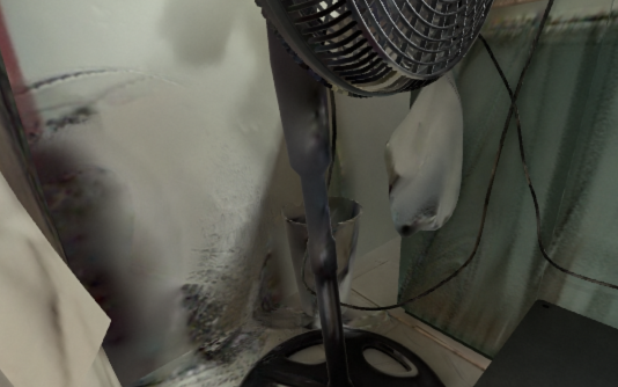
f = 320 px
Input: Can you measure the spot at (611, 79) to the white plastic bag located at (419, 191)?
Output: 13.7 inches.
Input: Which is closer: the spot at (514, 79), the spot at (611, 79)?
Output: The spot at (611, 79).
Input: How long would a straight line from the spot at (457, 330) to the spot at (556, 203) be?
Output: 16.8 inches.
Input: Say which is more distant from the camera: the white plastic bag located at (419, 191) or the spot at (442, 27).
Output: The white plastic bag located at (419, 191).
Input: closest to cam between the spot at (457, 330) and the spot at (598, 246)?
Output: The spot at (598, 246).
